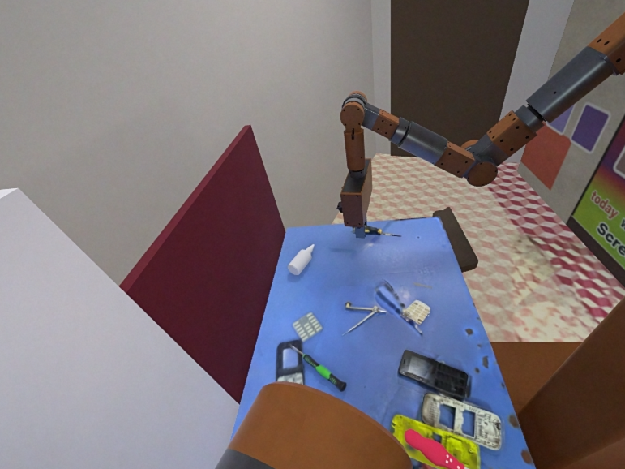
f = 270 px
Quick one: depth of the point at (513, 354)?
84.5 centimetres

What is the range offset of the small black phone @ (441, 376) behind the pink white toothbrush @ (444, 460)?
7.6 centimetres

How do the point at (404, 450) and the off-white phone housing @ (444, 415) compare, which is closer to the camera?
the point at (404, 450)

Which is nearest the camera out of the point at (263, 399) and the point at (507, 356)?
the point at (263, 399)

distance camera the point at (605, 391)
41.6 centimetres

